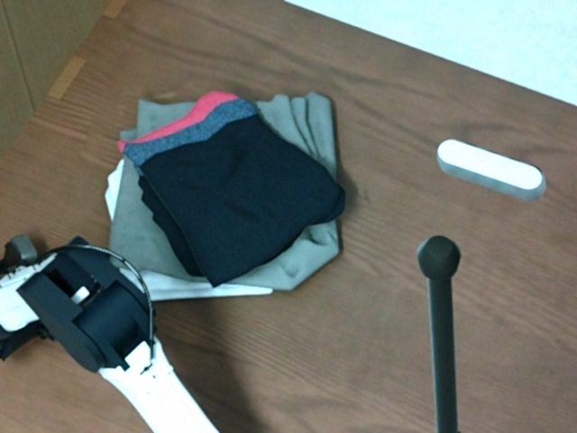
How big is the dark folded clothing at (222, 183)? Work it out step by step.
Actual size ≈ 20.0 cm
Edges: (157, 225), (288, 141)
Apparent size = √((288 - 157)² + (225 - 141)²) = 156 px
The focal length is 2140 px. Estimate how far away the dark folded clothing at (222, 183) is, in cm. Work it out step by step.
Depth = focal length · actual size / apparent size = 2140 · 20.0 / 156 = 274.4 cm
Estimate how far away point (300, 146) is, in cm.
276.3
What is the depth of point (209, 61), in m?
2.93
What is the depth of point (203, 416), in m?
2.36
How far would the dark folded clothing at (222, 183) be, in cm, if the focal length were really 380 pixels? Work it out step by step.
Depth = focal length · actual size / apparent size = 380 · 20.0 / 156 = 48.7 cm
